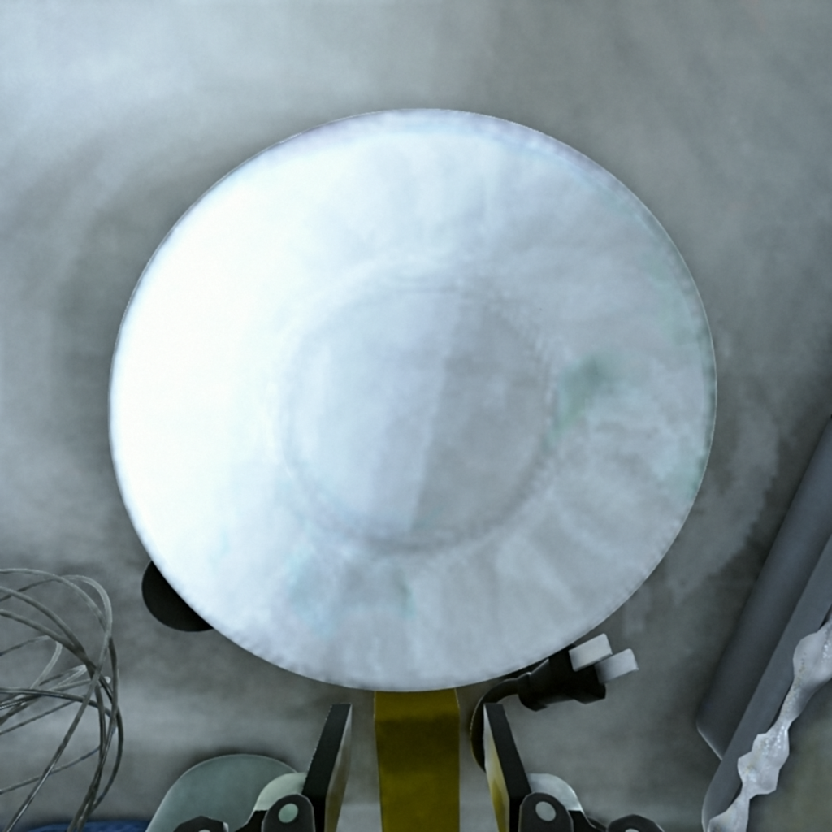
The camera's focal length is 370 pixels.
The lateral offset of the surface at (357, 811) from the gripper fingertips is 0.026 m left.
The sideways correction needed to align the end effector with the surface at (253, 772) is 0.061 m left.
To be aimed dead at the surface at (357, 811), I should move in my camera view down.
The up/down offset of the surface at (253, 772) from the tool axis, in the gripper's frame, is 0.019 m down.
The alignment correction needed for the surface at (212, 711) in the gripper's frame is 0.077 m left and 0.002 m up.
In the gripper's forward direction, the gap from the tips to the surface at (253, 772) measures 0.006 m.
